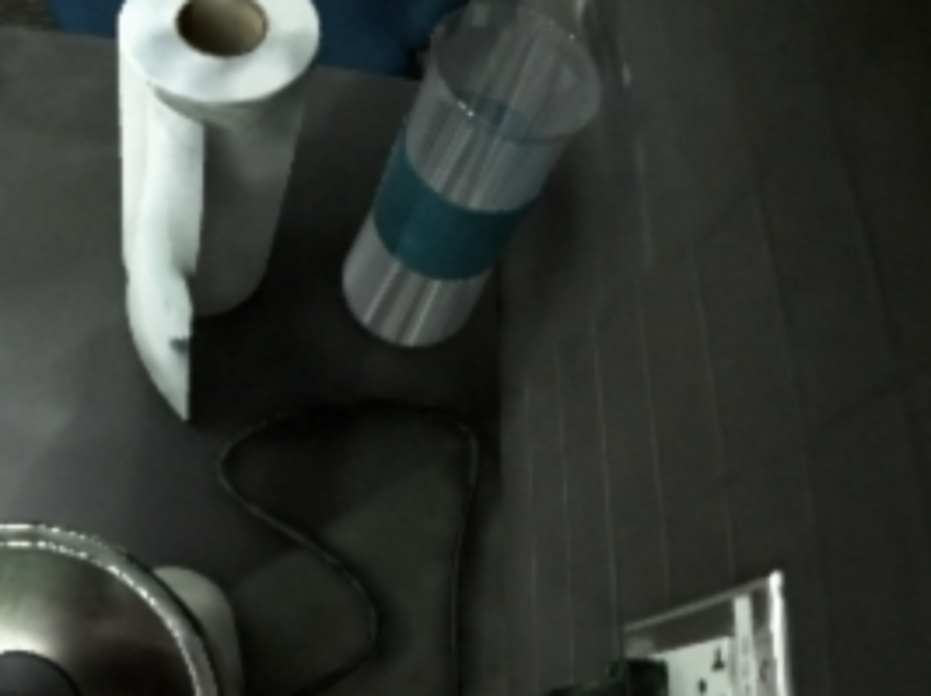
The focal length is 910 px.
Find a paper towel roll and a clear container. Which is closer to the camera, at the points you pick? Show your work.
Paper towel roll: pixel (218, 208), depth ≈ 44.4 cm
Clear container: pixel (488, 145), depth ≈ 40.2 cm
Comparison: 40.2 < 44.4
Answer: clear container
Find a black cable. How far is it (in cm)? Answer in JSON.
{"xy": [355, 662], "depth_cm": 47.4}
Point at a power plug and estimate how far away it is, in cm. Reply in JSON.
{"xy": [638, 694], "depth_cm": 30.3}
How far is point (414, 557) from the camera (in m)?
0.517
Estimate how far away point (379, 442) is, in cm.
54.4
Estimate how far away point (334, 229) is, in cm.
60.4
